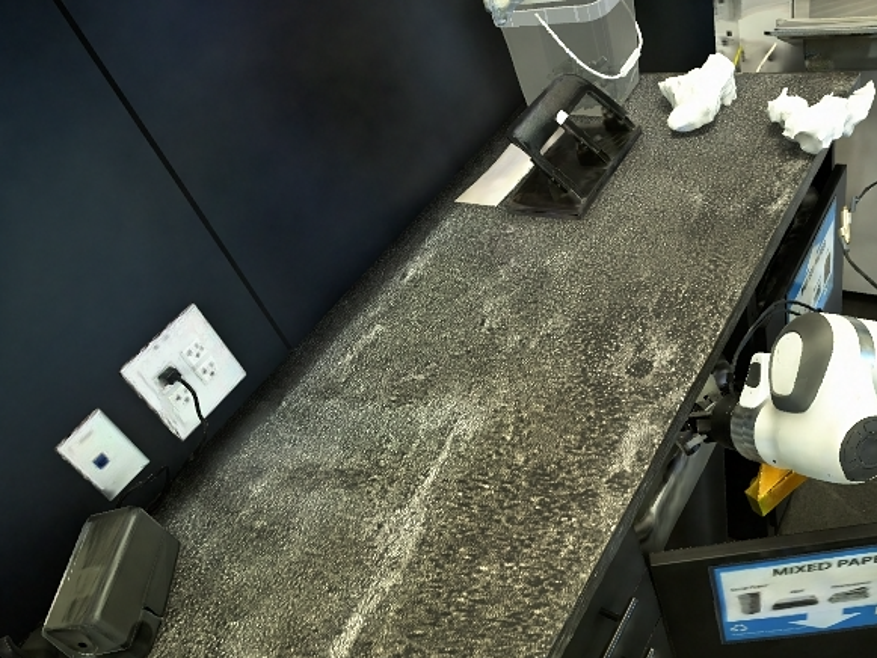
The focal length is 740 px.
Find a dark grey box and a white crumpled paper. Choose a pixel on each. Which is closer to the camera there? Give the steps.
Dark grey box: pixel (116, 613), depth ≈ 85.3 cm
White crumpled paper: pixel (695, 91), depth ≈ 129.0 cm
Compare the depths: 85.3 < 129.0
Closer: dark grey box
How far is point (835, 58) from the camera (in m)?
1.505
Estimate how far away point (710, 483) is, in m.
1.326
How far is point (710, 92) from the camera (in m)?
1.284
